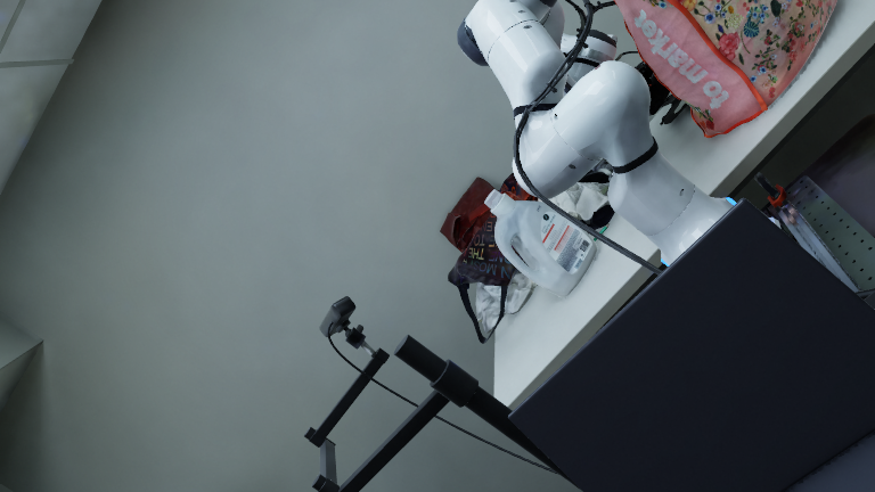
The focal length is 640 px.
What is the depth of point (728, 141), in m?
1.373
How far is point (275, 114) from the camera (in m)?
2.088
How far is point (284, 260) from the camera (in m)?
2.242
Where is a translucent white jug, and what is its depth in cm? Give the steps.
Position in the image: (545, 244)
Endpoints: (491, 209), (584, 273)
Apparent size = √((584 − 491)² + (273 − 209)²) = 113 px
Real size ≈ 27.8 cm
Distance = focal length × real size / apparent size = 640 × 27.8 / 113 = 157.5 cm
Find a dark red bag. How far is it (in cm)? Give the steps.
Position in the image: (488, 270)
Endpoints: (458, 259), (506, 290)
Apparent size = √((506 − 458)² + (290 − 259)²) = 57 px
Real size ≈ 16.8 cm
Distance = focal length × real size / apparent size = 640 × 16.8 / 57 = 188.6 cm
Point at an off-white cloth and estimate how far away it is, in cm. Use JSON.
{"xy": [595, 202], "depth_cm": 171.7}
